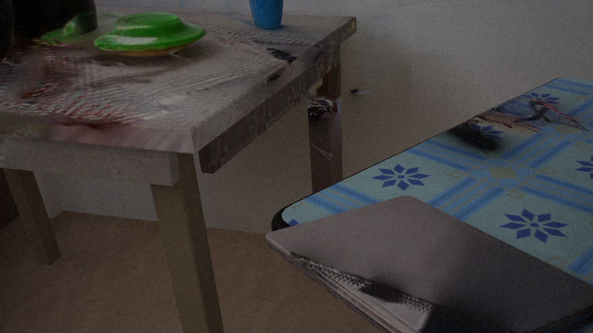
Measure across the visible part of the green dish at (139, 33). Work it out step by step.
Actual size ~ 21.3 cm
Edges: (98, 36), (201, 27)
Size in the image = sqrt((201 - 98)**2 + (36 - 27)**2) = 103 px
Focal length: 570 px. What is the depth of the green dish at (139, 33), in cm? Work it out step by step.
Depth = focal length * actual size / size in the image = 570 * 21.3 / 103 = 117.9 cm
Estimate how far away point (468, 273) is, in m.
0.63
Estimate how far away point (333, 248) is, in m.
0.68
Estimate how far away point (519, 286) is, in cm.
60.5
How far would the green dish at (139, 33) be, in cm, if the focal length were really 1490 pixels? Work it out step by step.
Depth = focal length * actual size / size in the image = 1490 * 21.3 / 103 = 308.1 cm
